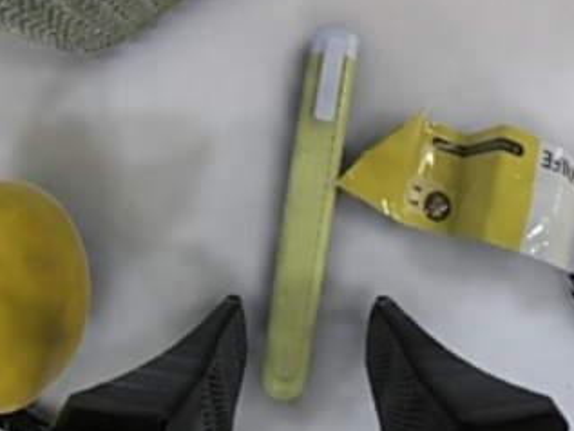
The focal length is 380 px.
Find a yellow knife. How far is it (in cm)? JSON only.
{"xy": [290, 270], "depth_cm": 11.6}
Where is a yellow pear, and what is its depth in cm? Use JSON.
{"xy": [6, 332], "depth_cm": 7.0}
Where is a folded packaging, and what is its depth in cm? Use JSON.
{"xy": [491, 171], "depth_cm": 10.7}
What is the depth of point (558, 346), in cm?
13.4
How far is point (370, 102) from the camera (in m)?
0.124
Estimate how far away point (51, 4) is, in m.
0.065
